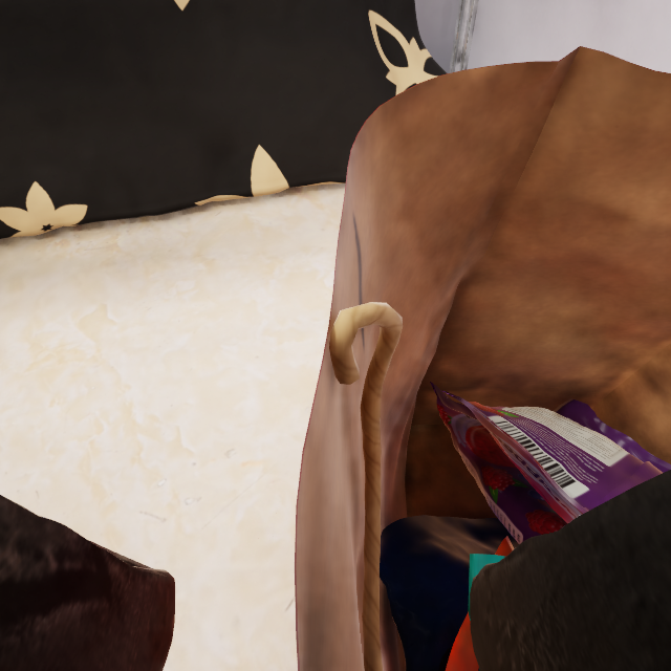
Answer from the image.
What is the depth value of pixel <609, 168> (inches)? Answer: 6.1 inches
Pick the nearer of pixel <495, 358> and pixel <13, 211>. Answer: Pixel <495, 358>
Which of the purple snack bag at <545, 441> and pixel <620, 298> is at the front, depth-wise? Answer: The purple snack bag at <545, 441>
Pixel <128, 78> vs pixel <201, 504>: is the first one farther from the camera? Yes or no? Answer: Yes
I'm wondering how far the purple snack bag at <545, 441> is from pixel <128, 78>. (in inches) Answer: 18.3 inches
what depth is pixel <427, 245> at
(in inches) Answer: 6.6 inches
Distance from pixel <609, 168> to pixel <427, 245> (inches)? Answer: 2.3 inches
